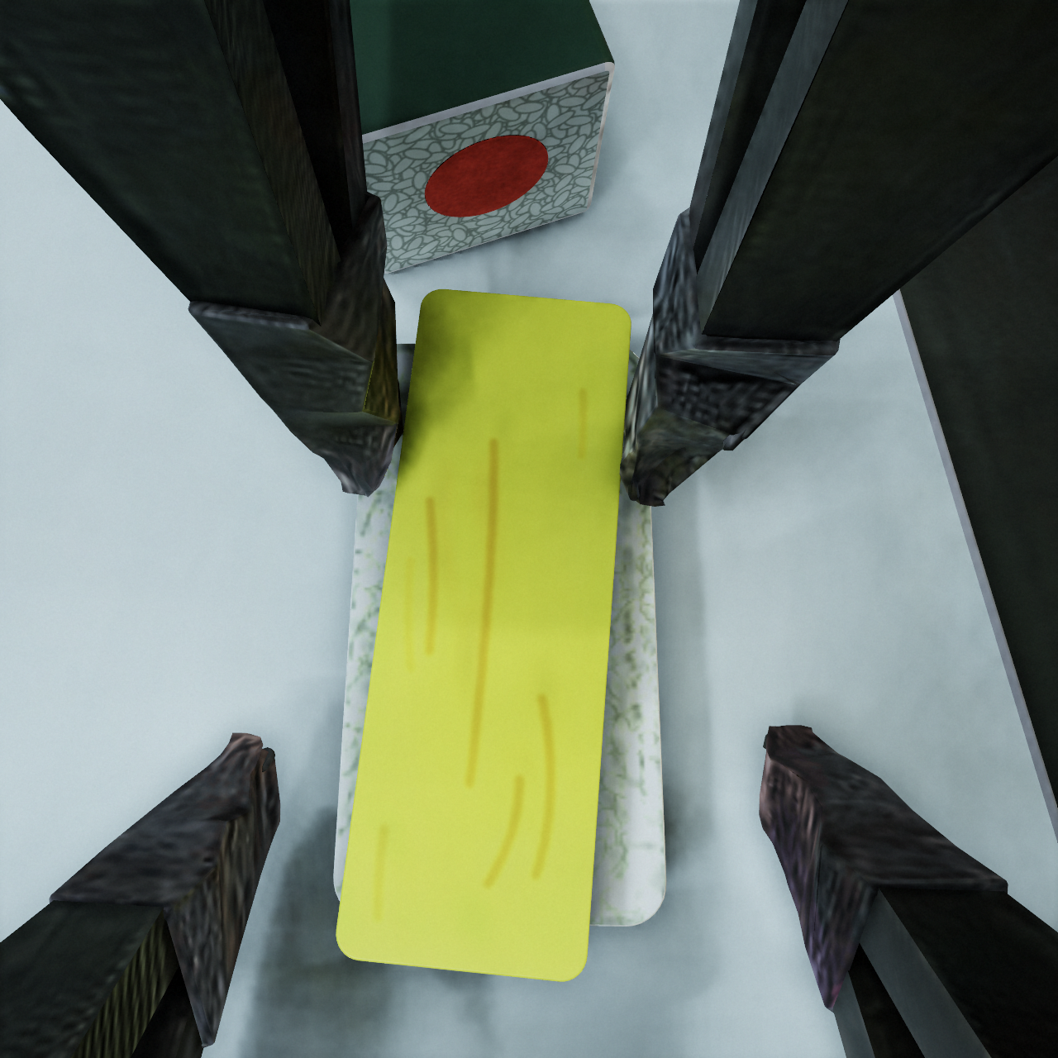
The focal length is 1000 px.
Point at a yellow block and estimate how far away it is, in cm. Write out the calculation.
Pixel: (507, 409)
Edges: (459, 971), (520, 295)
Size in the image = √((520 − 459)² + (971 − 295)²) = 679 px
Real size ≈ 7.4 cm
Depth = focal length × real size / size in the image = 1000 × 7.4 / 679 = 10.9 cm
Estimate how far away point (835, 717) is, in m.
0.141
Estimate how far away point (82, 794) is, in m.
0.138
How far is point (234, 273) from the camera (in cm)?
8.2
